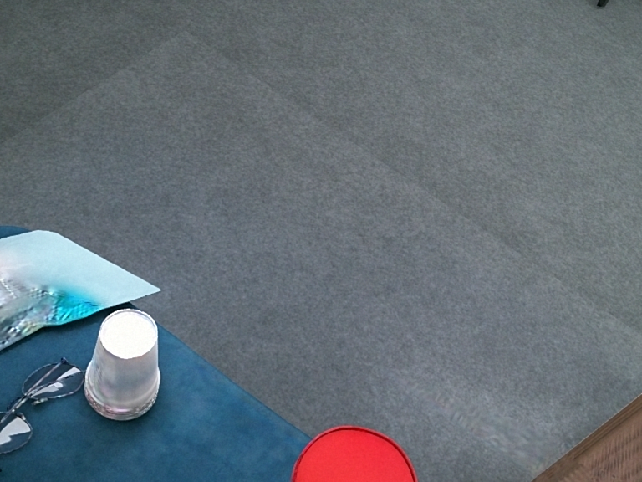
Is the eyeglasses at [54, 374] less than 1.7 m from the camera? Format: JSON -> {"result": true}
Tell me the distance from the viewpoint to pixel [236, 176]. (in m) Format: JSON -> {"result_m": 2.06}
Tell me if pixel [175, 20] is beyond 1 m from the camera. Format: JSON -> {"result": true}
depth from camera for pixel [480, 280]
(in m) Format: JSON -> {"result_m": 2.06}
How far do you reckon pixel [480, 280] is from the eyeglasses at [54, 374]? (in m) Format: JSON -> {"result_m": 1.43}
Find the distance between pixel [282, 264] and the camera. (in m) Format: JSON -> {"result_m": 1.92}
